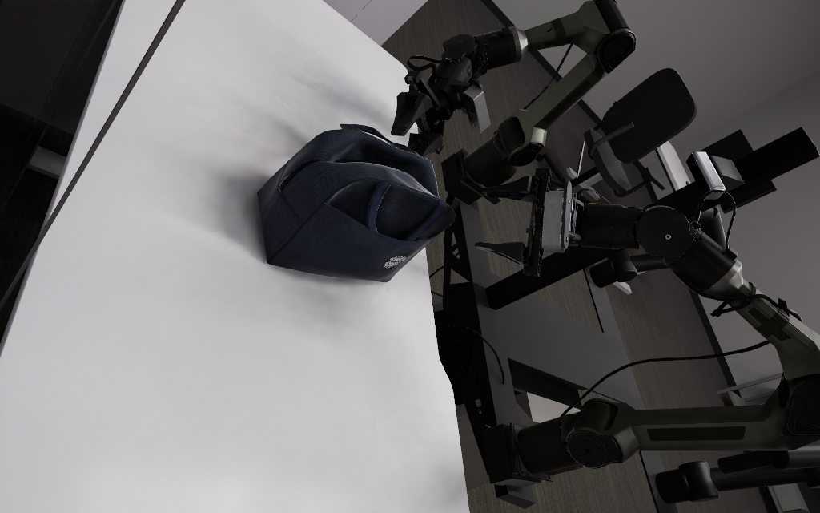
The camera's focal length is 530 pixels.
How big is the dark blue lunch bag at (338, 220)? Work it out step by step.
Actual size ≈ 24.0 cm
Edges: (286, 268), (414, 151)
Size in pixels = sqrt((414 - 286)^2 + (268 - 151)^2) = 173 px
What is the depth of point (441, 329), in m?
1.32
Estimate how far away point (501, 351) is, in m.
1.05
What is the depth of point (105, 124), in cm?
36.1
